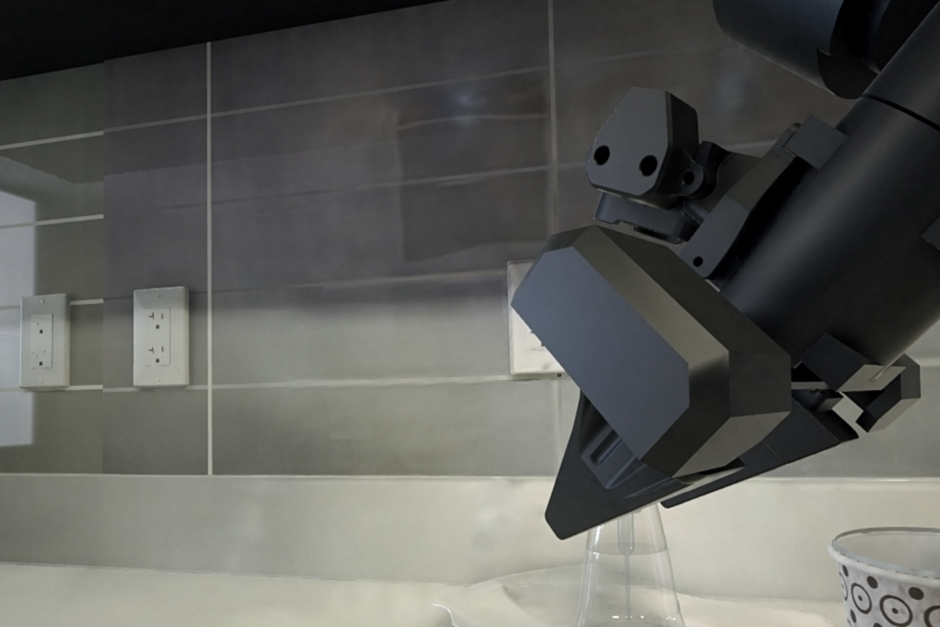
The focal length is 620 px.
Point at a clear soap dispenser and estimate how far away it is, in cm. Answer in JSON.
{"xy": [631, 549], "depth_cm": 44.8}
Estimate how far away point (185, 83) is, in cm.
72.1
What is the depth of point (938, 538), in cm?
28.8
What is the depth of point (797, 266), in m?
0.167
